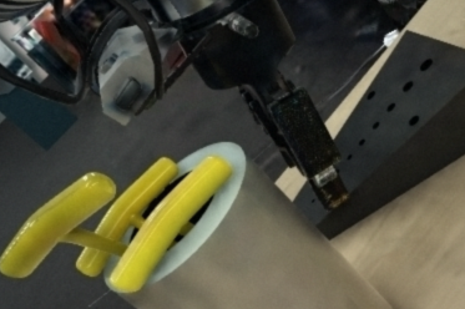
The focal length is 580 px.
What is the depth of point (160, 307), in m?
0.285
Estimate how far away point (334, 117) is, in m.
0.600
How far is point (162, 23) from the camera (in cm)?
38.6
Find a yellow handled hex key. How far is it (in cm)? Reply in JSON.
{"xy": [198, 186], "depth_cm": 28.1}
